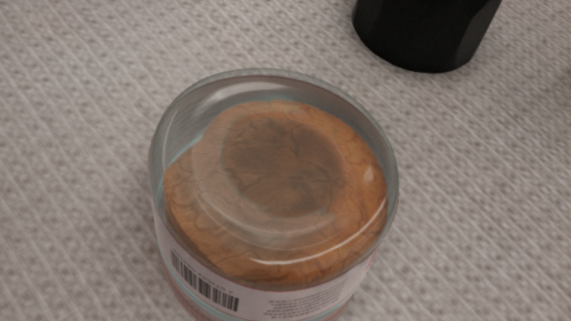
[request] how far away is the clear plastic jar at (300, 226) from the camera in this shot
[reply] 18.5 cm.
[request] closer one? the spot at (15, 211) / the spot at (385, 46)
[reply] The spot at (15, 211).
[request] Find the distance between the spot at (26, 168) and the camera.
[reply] 26.0 cm.
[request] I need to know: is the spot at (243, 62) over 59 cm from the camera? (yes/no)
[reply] No.
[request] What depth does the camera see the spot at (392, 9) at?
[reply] 30.3 cm.
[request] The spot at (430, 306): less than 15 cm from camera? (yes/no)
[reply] No.
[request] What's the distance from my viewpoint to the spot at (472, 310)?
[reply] 25.0 cm.
